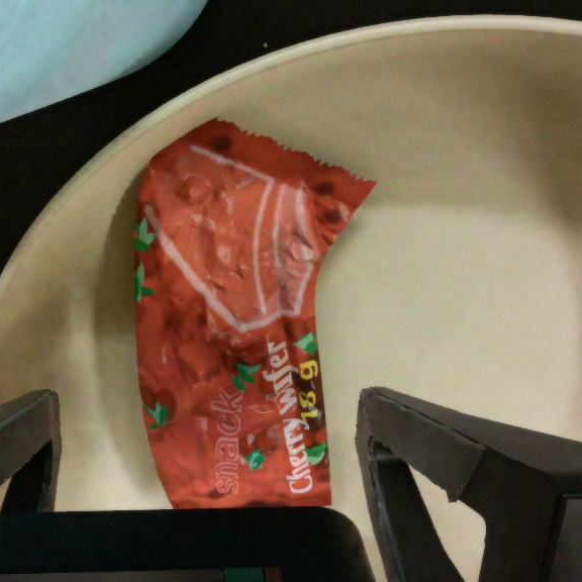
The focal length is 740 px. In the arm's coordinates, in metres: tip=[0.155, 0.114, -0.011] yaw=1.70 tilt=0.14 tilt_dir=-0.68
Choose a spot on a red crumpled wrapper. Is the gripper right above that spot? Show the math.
Red crumpled wrapper: pixel (198, 238)
Going straight down, the gripper lands at: (216, 363)
Error right in the picture ≈ -0.004 m
Error up in the picture ≈ 0.031 m
Picture right, in the arm's axes = (cos(yaw), sin(yaw)) = (cos(1.70), sin(1.70)) = (-0.129, 0.992)
Picture up, in the arm's axes = (-sin(yaw), cos(yaw)) = (-0.992, -0.129)
Move = error right * picture right + error up * picture up = -0.004 * (-0.129, 0.992) + 0.031 * (-0.992, -0.129) = (-0.030, -0.008) m
New position = tip + move = (0.155, 0.114) + (-0.030, -0.008) = (0.125, 0.106) m
Distance to move = sqrt((-0.030)^2 + (-0.008)^2) = 0.031 m
Lined up (within 0.02 m)? 0.031 >= 0.02, so no
